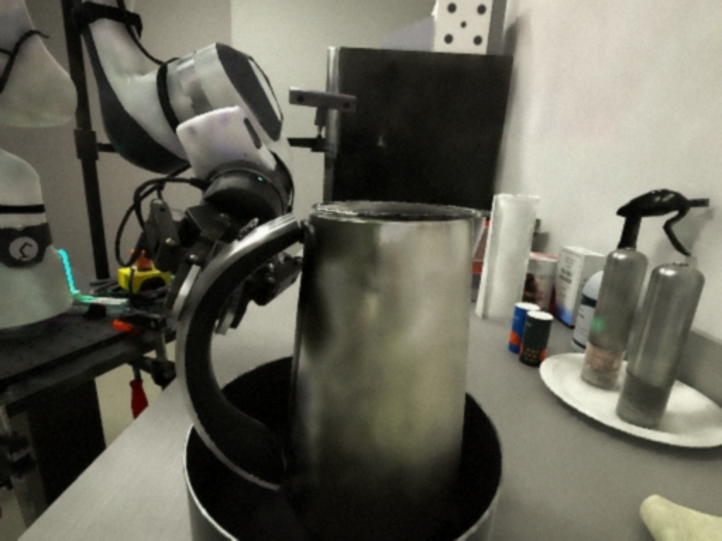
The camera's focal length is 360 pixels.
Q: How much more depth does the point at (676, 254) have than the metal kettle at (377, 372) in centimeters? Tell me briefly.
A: I'd say 39.4 centimetres.
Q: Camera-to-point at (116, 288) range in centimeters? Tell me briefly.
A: Close to 74.4 centimetres.
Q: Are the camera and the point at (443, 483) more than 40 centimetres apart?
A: no
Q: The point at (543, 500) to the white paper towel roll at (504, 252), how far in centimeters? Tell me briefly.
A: They're about 51.4 centimetres apart.
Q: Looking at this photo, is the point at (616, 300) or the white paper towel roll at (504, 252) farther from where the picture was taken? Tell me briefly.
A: The white paper towel roll at (504, 252) is farther.
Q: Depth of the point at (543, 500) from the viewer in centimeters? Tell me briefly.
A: I'd say 35.5 centimetres.
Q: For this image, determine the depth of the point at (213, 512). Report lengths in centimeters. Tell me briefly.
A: Around 30.6 centimetres.
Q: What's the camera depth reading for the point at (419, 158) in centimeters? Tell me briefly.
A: That's 143.4 centimetres.
